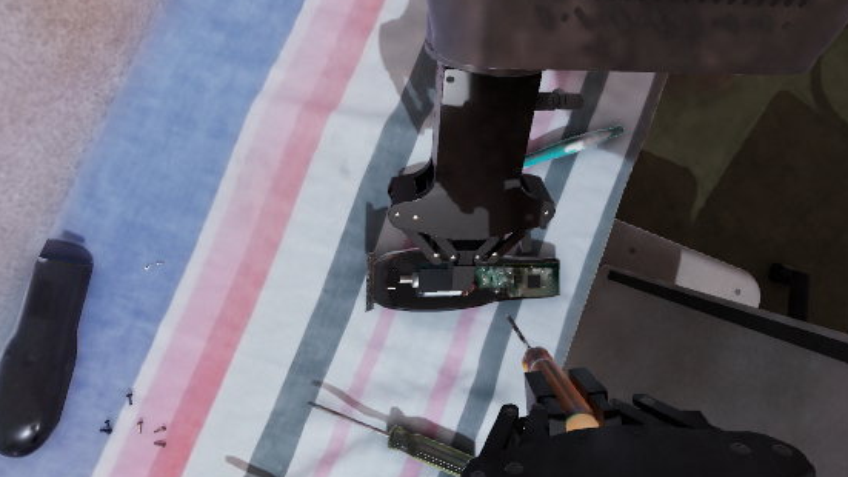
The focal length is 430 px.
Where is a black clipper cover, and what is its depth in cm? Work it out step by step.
Pixel: (25, 408)
Opposite edges: (9, 458), (65, 258)
Size in pixels = √((65 − 9)² + (458 − 258)²) = 208 px
Actual size ≈ 13.5 cm
Distance = focal length × actual size / size in pixels = 430 × 13.5 / 208 = 27.9 cm
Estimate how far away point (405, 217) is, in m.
0.22
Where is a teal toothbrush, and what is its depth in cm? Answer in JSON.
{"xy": [587, 139], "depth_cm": 33.2}
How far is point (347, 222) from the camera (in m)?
0.32
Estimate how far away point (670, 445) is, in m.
0.12
